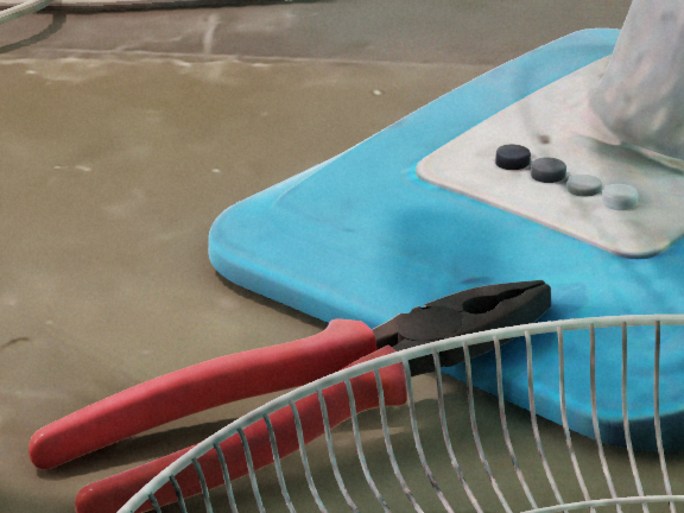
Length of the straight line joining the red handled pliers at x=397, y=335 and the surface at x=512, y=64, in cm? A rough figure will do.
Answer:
Around 23 centimetres, point to point.
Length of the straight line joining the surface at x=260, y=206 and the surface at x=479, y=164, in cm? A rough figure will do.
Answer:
Around 9 centimetres, point to point.
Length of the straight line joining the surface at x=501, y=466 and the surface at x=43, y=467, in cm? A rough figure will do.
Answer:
Around 15 centimetres, point to point.
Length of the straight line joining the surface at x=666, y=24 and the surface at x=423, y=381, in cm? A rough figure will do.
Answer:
Around 19 centimetres, point to point.
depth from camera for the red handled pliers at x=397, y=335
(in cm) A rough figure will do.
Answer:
94 centimetres or so.
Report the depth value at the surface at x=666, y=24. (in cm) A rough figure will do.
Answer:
Estimated at 106 centimetres.
